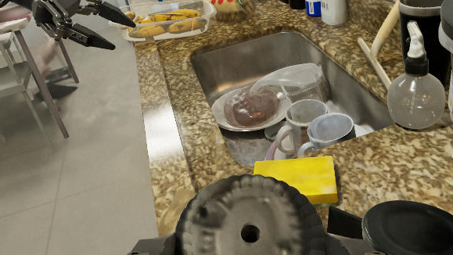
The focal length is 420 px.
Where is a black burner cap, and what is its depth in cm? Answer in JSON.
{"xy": [440, 245], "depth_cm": 36.7}
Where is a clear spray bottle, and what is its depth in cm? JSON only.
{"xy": [414, 92], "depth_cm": 62.7}
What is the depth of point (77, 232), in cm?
187.5
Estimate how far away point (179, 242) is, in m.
0.210
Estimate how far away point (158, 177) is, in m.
0.642
